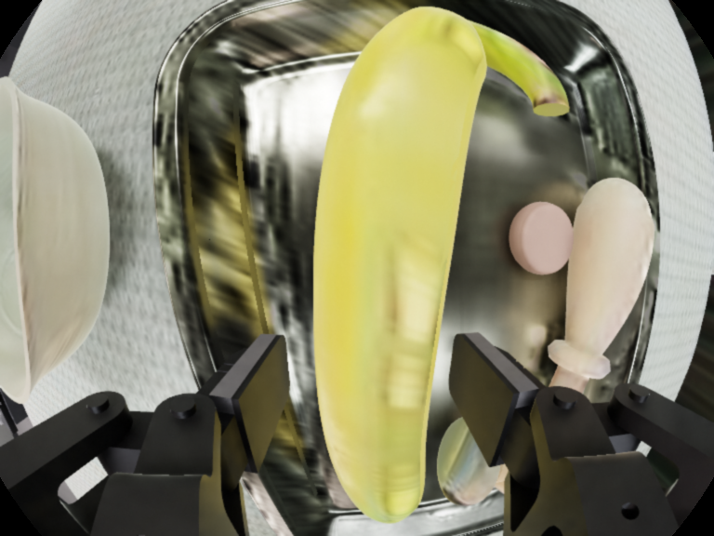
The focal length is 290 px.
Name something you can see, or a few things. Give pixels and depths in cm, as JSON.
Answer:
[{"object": "yellow banana", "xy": [357, 341], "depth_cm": 6.1}, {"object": "toy hammer", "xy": [602, 217], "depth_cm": 6.5}]

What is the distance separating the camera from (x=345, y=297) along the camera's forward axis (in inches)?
2.42

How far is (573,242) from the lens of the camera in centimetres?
7.9

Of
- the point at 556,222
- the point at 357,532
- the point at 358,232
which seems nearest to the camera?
the point at 358,232

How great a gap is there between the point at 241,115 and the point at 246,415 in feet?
0.30

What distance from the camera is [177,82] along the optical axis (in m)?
0.07

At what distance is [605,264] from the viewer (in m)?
0.06

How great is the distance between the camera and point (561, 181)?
0.09 meters

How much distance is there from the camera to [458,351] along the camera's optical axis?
0.260 feet

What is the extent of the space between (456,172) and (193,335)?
0.09 meters

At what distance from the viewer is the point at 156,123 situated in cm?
6.7

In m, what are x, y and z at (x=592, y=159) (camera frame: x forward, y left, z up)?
(0.084, -0.098, 0.045)

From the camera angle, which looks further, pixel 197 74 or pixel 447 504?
pixel 447 504

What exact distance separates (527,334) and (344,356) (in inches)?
3.06

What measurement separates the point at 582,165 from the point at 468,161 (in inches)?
2.15

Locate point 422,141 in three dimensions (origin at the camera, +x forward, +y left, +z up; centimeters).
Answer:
(5.3, -1.3, 2.6)

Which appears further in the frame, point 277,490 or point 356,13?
point 277,490

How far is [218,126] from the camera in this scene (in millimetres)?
78
